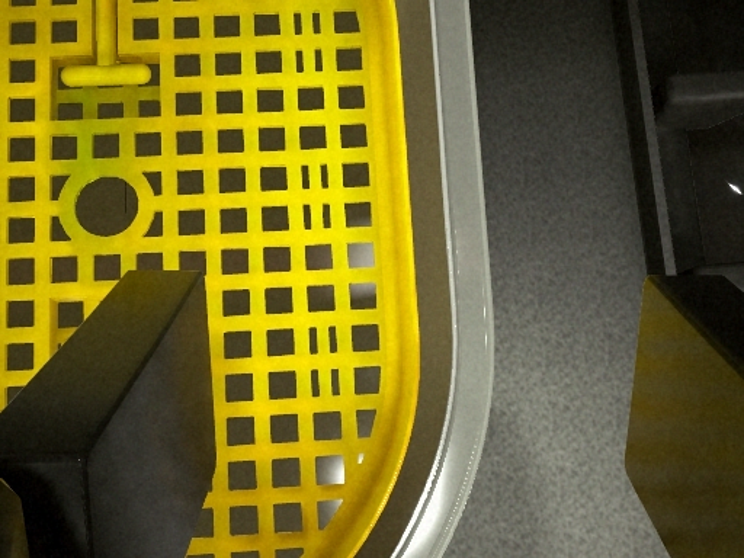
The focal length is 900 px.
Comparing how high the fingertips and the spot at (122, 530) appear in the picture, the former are higher.
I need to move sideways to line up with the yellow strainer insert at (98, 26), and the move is 7.9 cm to the left.
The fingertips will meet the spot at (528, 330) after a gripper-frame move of 3.8 cm to the right, 5.5 cm down and 15.1 cm forward.
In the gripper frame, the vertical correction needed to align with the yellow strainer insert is 2.6 cm up.
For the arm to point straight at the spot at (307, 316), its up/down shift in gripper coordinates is 4.4 cm down.
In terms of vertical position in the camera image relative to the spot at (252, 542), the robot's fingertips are further up.
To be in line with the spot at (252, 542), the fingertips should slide 3.4 cm to the left.
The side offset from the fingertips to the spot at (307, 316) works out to 2.2 cm to the left.
